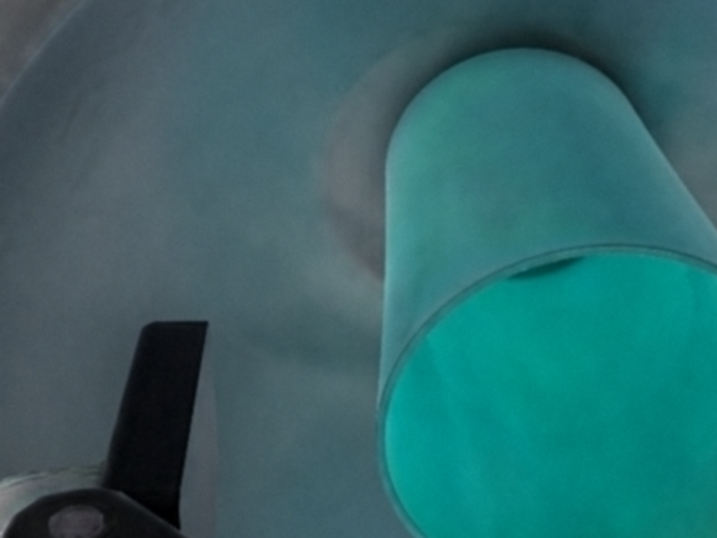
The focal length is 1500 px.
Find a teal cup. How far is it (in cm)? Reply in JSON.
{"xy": [542, 242], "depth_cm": 15.8}
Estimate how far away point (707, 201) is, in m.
0.226
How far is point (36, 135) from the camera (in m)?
0.182
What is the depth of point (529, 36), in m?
0.216
